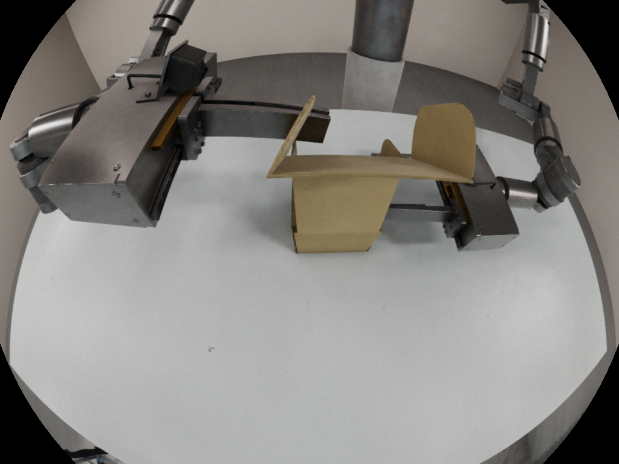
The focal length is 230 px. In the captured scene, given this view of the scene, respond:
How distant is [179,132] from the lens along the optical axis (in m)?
0.119

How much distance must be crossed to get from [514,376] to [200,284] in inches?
20.83

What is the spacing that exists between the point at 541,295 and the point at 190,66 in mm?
595

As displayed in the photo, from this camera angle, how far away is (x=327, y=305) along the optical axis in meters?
0.284

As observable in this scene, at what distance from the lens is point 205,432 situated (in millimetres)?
196

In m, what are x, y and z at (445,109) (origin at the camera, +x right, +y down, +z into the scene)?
(0.078, -0.070, 0.101)

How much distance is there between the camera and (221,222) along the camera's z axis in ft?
1.123

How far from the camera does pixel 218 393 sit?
0.226 meters

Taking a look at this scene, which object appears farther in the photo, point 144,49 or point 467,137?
point 144,49

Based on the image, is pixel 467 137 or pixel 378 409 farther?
pixel 378 409

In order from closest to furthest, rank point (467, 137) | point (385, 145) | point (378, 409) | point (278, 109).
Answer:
1. point (467, 137)
2. point (278, 109)
3. point (385, 145)
4. point (378, 409)

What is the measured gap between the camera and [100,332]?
0.808 ft

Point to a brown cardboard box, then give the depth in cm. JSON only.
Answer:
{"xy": [330, 194], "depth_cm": 19.4}

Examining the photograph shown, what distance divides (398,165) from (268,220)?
0.835 feet

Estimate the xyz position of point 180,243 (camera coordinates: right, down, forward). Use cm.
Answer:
(-20.9, 1.8, 32.6)

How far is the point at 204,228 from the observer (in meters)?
0.338

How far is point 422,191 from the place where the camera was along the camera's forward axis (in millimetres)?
370

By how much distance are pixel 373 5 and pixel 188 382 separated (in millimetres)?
768
